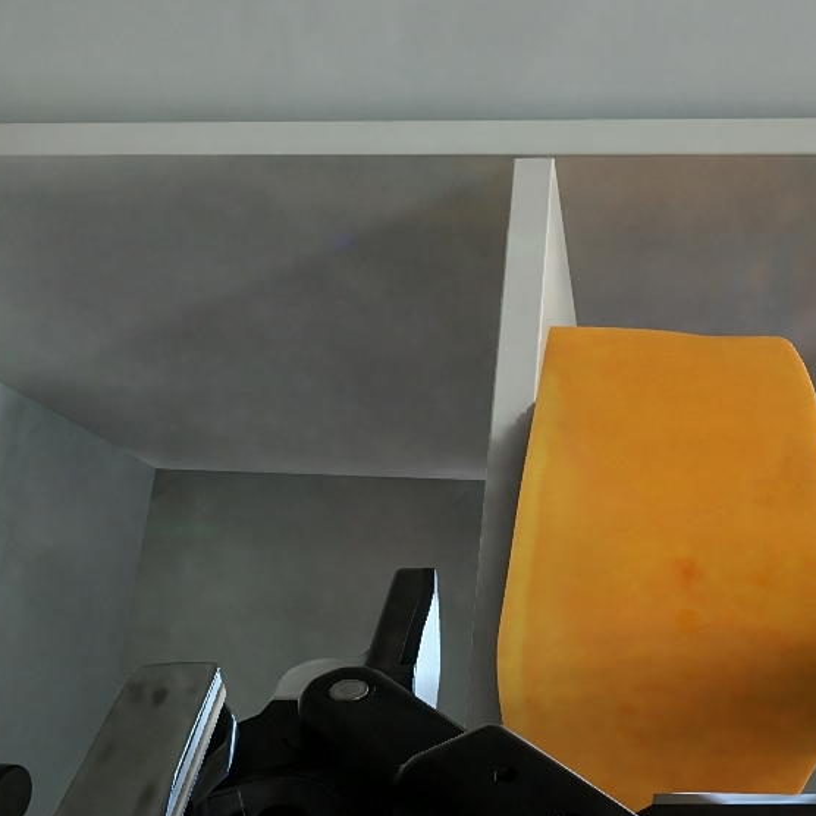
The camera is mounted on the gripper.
Which way must you shift to be aligned with the point at [595, 424]: left or right? left
How far in the gripper's pointing direction does the point at [464, 675] lie beyond the fingertips? I need it in centimeters. Round it. 24
How far should you strafe to line up with the point at [464, 675]? I need it in centimeters. Round it. Use signs: + is right. -6
what depth is the point at [595, 424] at
I need it in centimeters. Round it. 18
In the gripper frame, how far must I translate up or down so I'm aligned with the point at [464, 675]? I need it in centimeters. Round it. Count up as positive. -16
